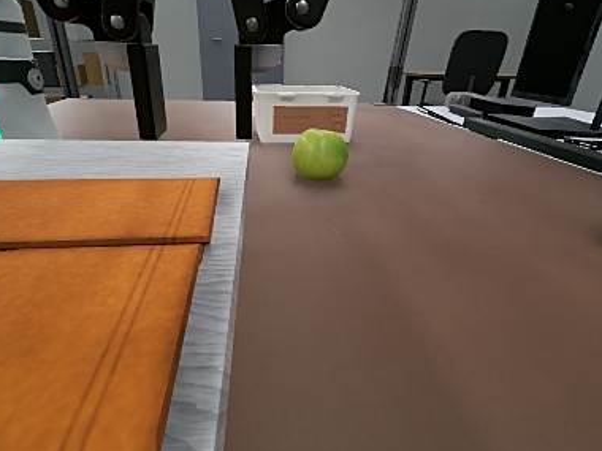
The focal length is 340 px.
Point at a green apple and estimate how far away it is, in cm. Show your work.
Pixel: (323, 154)
Edge pixels: (293, 150), (346, 161)
Apparent size = sqrt((346 - 293)^2 + (161 - 150)^2) = 54 px
Physical size: about 8.1 cm
Distance from the camera = focal length * physical size / apparent size = 340 * 8.1 / 54 = 51.0 cm
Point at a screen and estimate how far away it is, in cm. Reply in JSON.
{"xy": [583, 7], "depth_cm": 85.2}
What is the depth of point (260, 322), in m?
0.24
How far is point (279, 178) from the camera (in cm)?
52.4
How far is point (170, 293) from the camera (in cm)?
10.8
